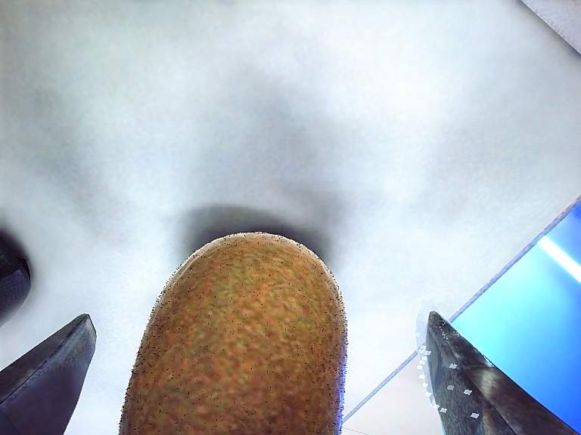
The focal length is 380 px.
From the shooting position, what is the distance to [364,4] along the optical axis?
8.1cm

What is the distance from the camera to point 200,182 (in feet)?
0.342

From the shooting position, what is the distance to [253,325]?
76 mm

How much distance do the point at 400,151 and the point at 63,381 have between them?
0.100 m

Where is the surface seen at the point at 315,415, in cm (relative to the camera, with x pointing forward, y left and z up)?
(7.5, -0.5, -3.9)

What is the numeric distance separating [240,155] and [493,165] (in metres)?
0.067

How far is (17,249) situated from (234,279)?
7.9cm

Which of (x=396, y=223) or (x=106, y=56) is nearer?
(x=106, y=56)

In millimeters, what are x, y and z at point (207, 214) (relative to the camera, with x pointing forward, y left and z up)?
(110, 24, 1)

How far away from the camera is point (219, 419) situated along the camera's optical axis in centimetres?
6.7

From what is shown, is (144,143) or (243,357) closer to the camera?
(243,357)

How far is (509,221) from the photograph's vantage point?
11.3 centimetres

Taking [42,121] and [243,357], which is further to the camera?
[42,121]

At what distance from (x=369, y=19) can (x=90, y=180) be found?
81 millimetres

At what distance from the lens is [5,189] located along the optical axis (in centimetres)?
10.5

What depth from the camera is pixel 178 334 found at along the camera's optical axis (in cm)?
7.7

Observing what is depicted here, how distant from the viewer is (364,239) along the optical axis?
0.379 feet
